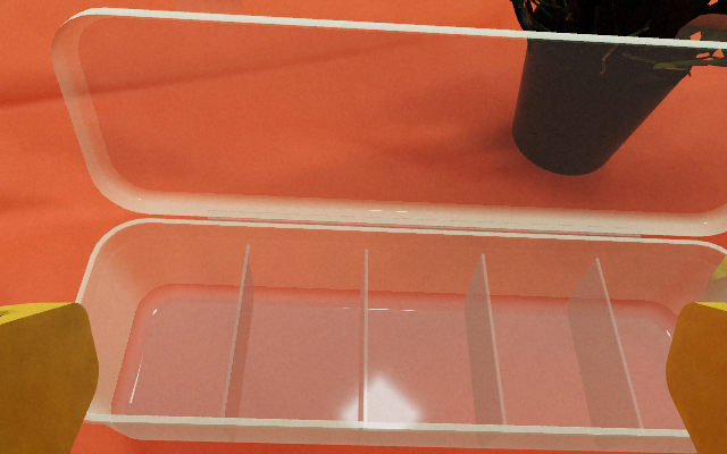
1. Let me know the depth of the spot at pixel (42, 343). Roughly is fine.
3 inches
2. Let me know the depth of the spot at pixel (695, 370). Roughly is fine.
3 inches
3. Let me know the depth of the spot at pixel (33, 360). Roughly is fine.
3 inches
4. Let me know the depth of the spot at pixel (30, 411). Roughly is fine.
3 inches
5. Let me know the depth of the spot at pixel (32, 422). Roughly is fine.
3 inches
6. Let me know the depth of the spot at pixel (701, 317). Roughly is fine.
3 inches
